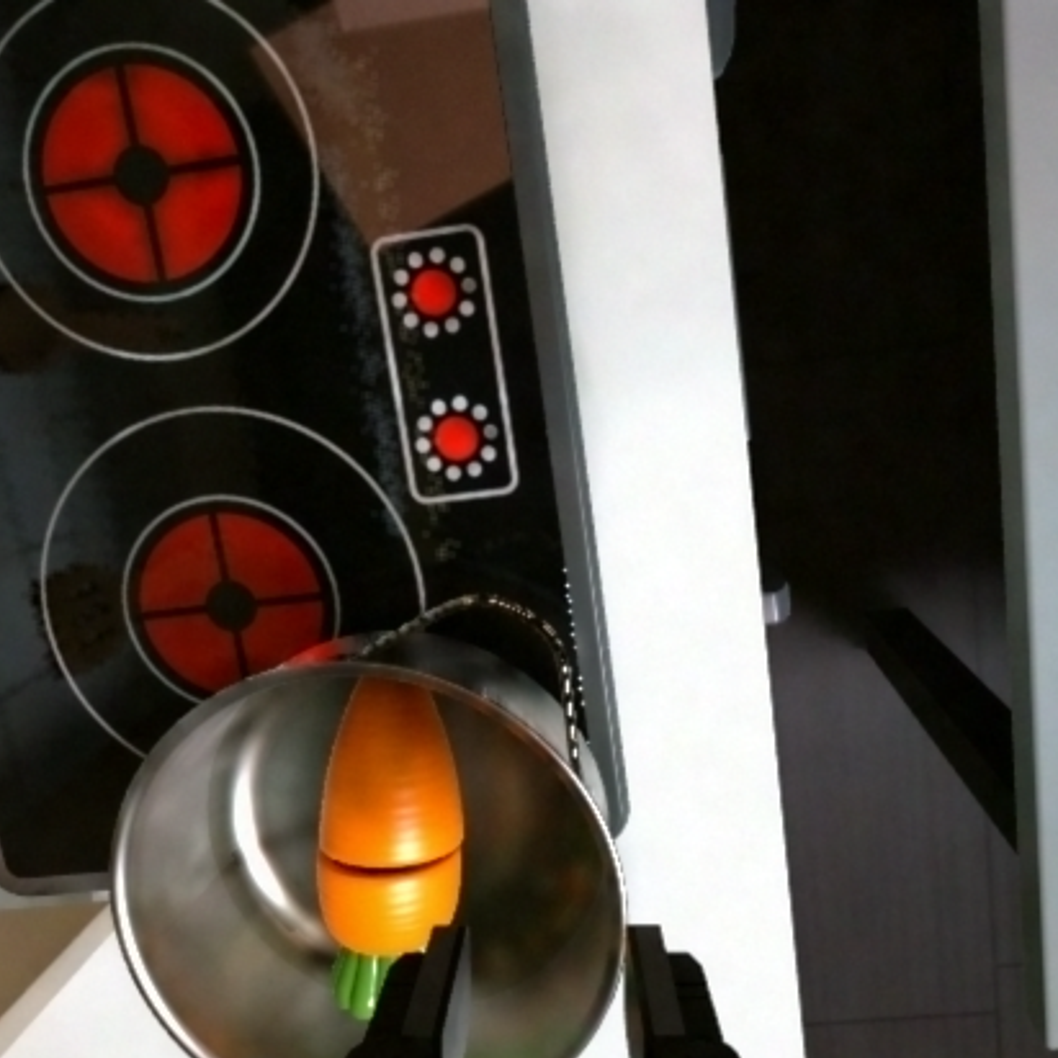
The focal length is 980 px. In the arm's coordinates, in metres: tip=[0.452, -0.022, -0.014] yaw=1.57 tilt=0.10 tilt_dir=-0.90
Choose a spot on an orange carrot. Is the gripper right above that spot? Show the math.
Orange carrot: pixel (400, 794)
Where the gripper would land: (575, 791)
Gap right in the picture: about -0.040 m
Gap up in the picture: about 0.014 m
Picture right, in the arm's axes = (cos(yaw), sin(yaw)) = (cos(1.57), sin(1.57)) = (0.001, 1.000)
Picture up, in the arm's axes = (-sin(yaw), cos(yaw)) = (-1.000, 0.001)
Move = gap right * picture right + gap up * picture up = -0.040 * (0.001, 1.000) + 0.014 * (-1.000, 0.001) = (-0.014, -0.040) m
Target = tip + move = (0.452, -0.022) + (-0.014, -0.040) = (0.438, -0.062) m
Length of the move = sqrt((-0.014)^2 + (-0.040)^2) = 0.042 m
Lined up (within 0.02 m)? 0.042 >= 0.02, so no
